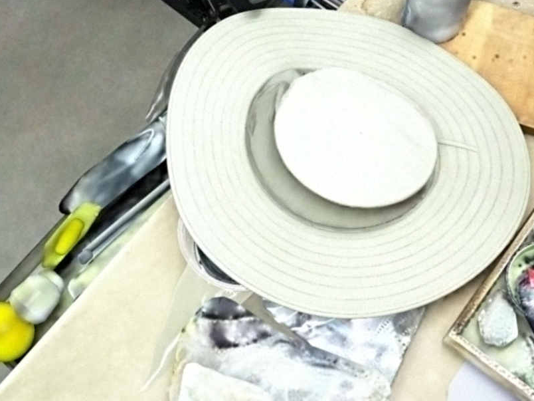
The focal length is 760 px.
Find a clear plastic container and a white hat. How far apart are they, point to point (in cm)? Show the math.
Clear plastic container: at (186, 245), depth ≈ 74.0 cm
White hat: at (305, 99), depth ≈ 71.5 cm
Gap across the image ≈ 18.1 cm
Depth gap = 74.0 − 71.5 = 2.5 cm
Distance = √(gap across the image² + depth gap²) = √(18.1² + 2.5²) = 18.3 cm
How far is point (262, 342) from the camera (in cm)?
73.1
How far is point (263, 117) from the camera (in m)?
0.744
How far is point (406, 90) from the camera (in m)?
0.826
